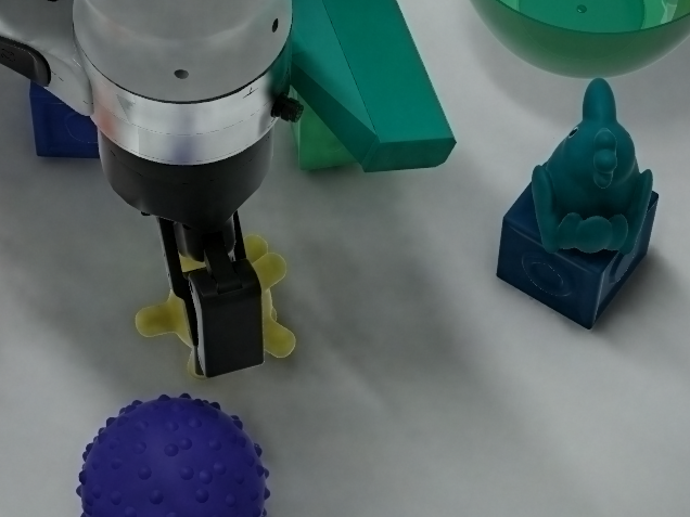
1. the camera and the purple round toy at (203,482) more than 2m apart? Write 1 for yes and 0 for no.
0
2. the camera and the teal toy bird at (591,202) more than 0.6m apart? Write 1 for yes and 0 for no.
1
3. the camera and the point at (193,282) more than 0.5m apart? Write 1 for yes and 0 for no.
1
